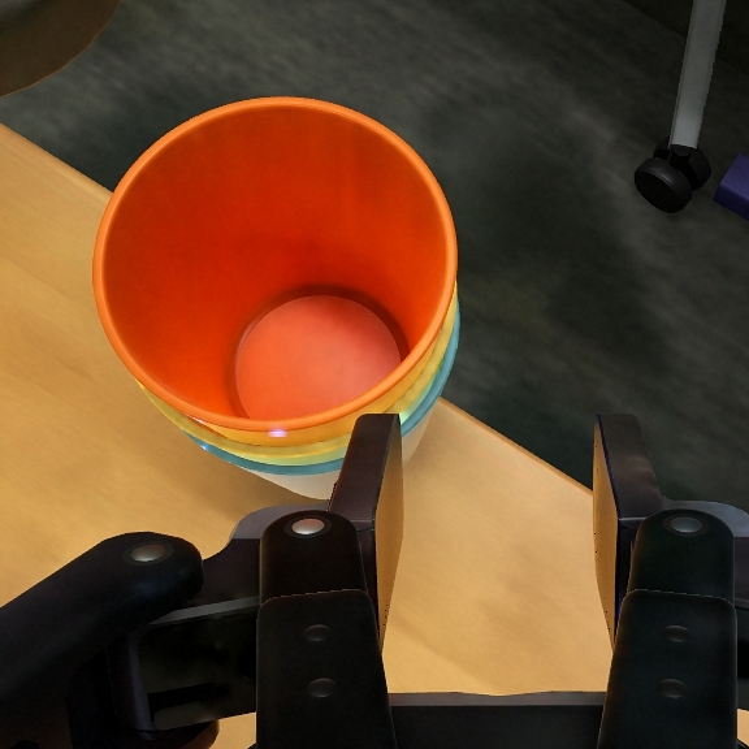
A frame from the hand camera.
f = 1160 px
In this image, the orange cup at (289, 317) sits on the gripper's left.
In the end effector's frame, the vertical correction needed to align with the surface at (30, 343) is 3.9 centimeters down.
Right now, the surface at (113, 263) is 11.0 centimeters from the gripper tips.
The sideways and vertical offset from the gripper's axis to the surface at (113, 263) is 8.3 centimeters left and 1.5 centimeters up.
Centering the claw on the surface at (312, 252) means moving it 5.0 centimeters left and 0.1 centimeters up.
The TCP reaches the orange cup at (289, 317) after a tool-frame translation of 5.9 centimeters left, 2.0 centimeters down and 14.2 centimeters forward.
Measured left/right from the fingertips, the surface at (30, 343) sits 14.7 centimeters left.
